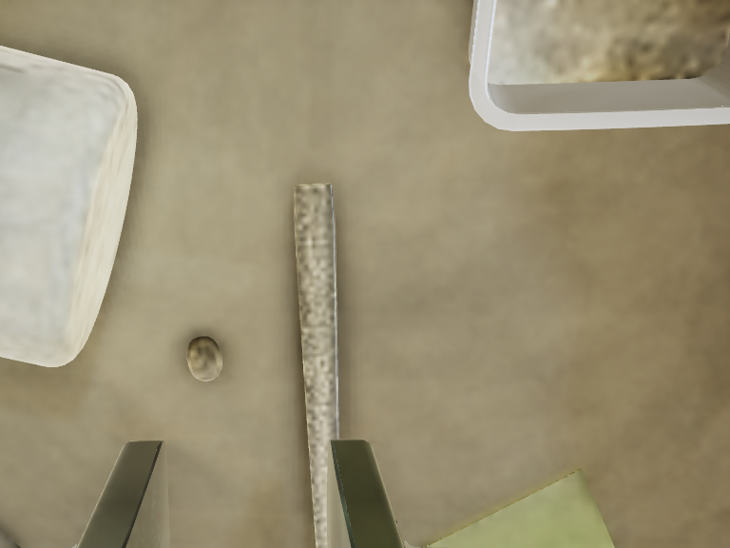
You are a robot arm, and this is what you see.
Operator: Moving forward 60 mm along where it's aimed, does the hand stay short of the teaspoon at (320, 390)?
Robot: no
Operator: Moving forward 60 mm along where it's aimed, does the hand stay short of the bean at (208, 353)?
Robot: no
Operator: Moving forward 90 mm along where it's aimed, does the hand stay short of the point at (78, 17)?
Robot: no
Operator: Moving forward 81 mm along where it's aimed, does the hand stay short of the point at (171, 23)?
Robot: no
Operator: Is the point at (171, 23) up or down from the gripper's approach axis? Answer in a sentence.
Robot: In the gripper frame, the vertical direction toward the point at (171, 23) is up.
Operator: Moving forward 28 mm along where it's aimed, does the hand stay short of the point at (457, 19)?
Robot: yes
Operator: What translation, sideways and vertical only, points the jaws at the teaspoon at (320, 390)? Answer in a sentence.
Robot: To center the teaspoon at (320, 390) on the tool axis, the gripper moves 15 mm to the right and 1 mm up.
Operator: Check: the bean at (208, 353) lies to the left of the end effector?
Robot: yes
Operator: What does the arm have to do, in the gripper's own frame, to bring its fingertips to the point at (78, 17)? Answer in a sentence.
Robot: Using the gripper's own axes, the move from the fingertips to the point at (78, 17) is 34 mm to the left, 80 mm up and 38 mm forward.
